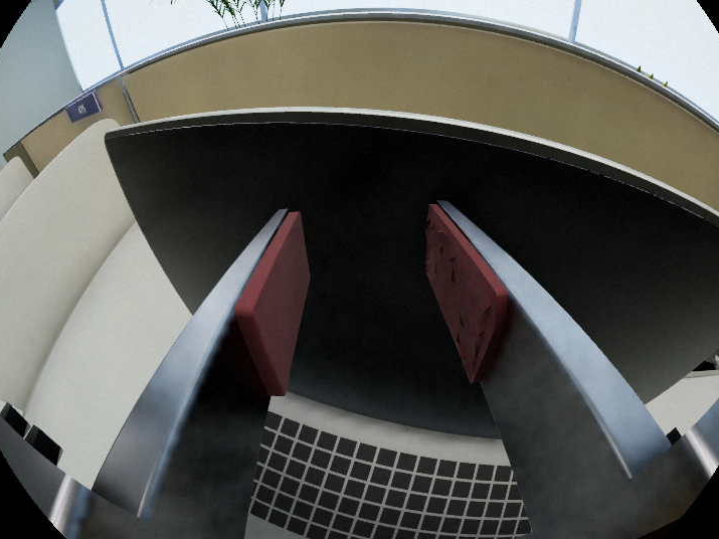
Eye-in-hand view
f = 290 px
[INFO] the point at (285, 31) left/right from fingers: Left by 0.082 metres
[INFO] the point at (464, 79) left/right from fingers: Right by 0.115 metres
[INFO] three-part gripper move to the point at (359, 188): Left by 0.001 metres, up by 0.014 metres, forward by 0.007 metres
[INFO] the point at (285, 31) along-axis offset from fingertips: 0.272 metres
[INFO] fingers to the point at (464, 79) forward along the approach axis: 0.234 metres
